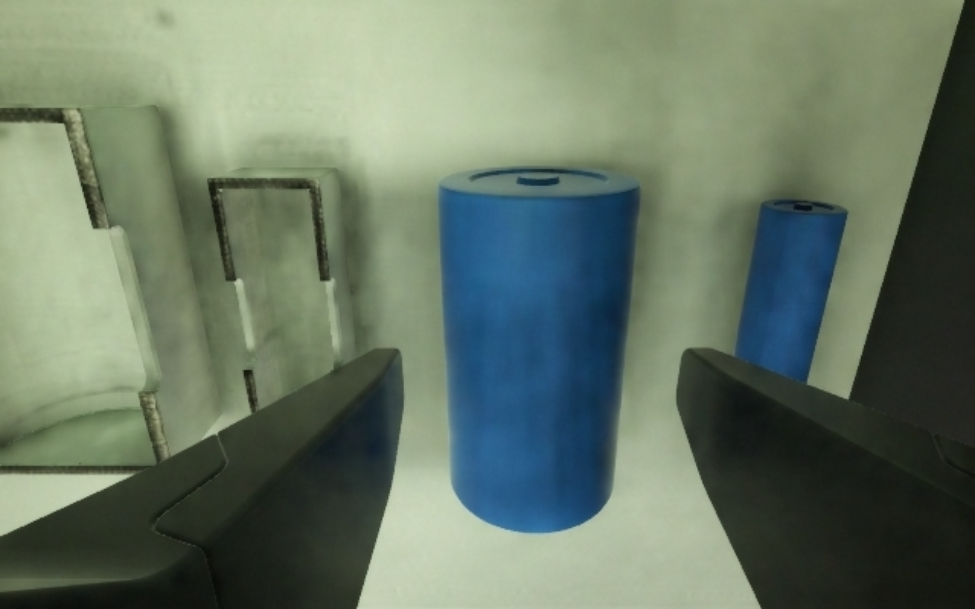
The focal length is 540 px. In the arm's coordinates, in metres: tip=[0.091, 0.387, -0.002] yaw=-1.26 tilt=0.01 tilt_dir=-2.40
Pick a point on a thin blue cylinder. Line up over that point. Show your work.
Thin blue cylinder: pixel (792, 285)
Going straight down, the gripper lands at: (528, 315)
Offset right in the picture ≈ 0.046 m
Offset up in the picture ≈ 0.012 m
Picture right, in the arm's axes = (cos(yaw), sin(yaw)) = (cos(-1.26), sin(-1.26)) = (0.306, -0.952)
Picture up, in the arm's axes = (-sin(yaw), cos(yaw)) = (0.952, 0.306)
Move = offset right × picture right + offset up × picture up = 0.046 × (0.306, -0.952) + 0.012 × (0.952, 0.306) = (0.026, -0.040) m
Goal = tip + move = (0.091, 0.387) + (0.026, -0.040) = (0.117, 0.347) m
Distance to move = √(0.026² + (-0.040)²) = 0.048 m
Lined up before the move (within 0.02 m)? 0.048 ≥ 0.02, so no
